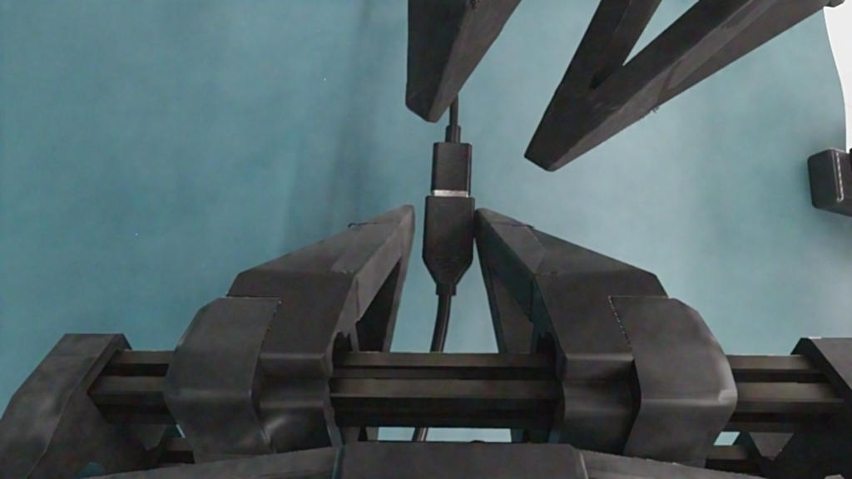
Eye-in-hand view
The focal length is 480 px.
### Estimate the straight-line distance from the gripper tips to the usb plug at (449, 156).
About 23 millimeters.

